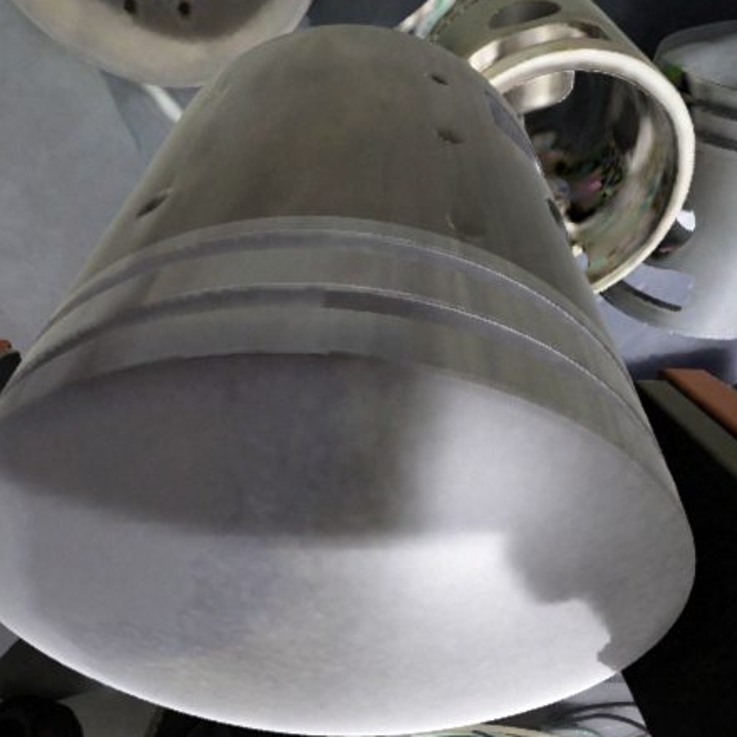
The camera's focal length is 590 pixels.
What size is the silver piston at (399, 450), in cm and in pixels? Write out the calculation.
Real size ≈ 5.0 cm
Endpoints: (92, 251), (671, 627)
Apparent size = sqrt((671 - 92)^2 + (627 - 251)^2) = 690 px
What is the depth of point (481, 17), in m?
0.13
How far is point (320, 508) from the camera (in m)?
0.03
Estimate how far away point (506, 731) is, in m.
0.60
